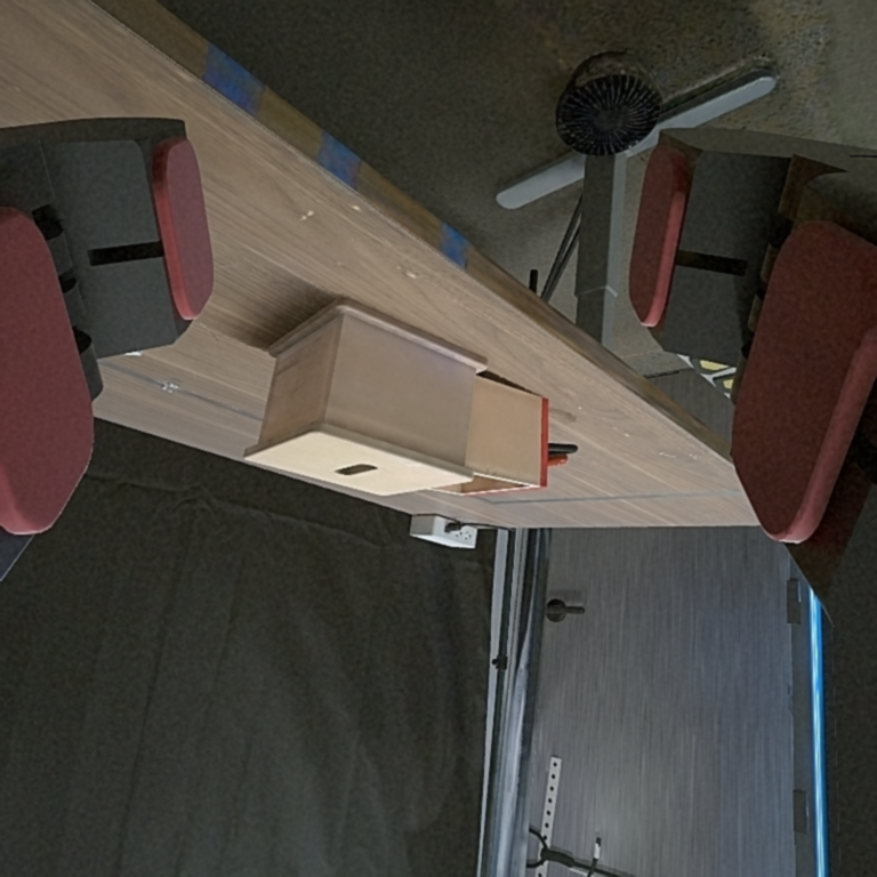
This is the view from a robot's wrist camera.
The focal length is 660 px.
How wide should I open the fingers to get around the wooden box at 342,371?
[1] 0.2 meters [2] 0.4 meters
1
Could you tell me whether the fan at 624,96 would fit into a gap 0.4 meters wide?
[1] Yes [2] No
1
Which is closer to the camera if you compare the white power strip at 449,526 and the wooden box at 342,371?
[1] the wooden box [2] the white power strip
1
